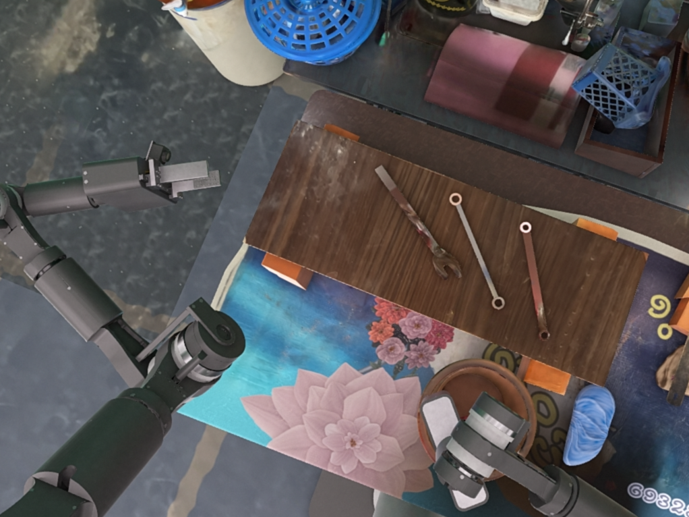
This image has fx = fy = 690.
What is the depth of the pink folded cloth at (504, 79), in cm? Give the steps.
True size ~ 25.8 cm
Edge pixels: (440, 55), (577, 106)
Size in pixels = sqrt((577 - 440)**2 + (106 - 55)**2) = 146 px
Depth = focal length * true size / size in pixels = 690 * 25.8 / 146 = 121.9 cm
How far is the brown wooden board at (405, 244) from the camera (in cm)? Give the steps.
True size ~ 58.8 cm
Edge pixels: (265, 192), (624, 326)
Size in pixels = sqrt((624 - 265)**2 + (326 - 192)**2) = 383 px
Depth = focal length * true size / size in pixels = 690 * 58.8 / 383 = 105.9 cm
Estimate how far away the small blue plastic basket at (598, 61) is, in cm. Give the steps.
True size ~ 12.5 cm
Edge pixels: (582, 66), (656, 98)
Size in pixels = sqrt((656 - 582)**2 + (98 - 66)**2) = 81 px
Depth = focal length * true size / size in pixels = 690 * 12.5 / 81 = 106.5 cm
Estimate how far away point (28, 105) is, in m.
2.103
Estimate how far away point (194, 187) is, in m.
1.000
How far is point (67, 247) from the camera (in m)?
2.035
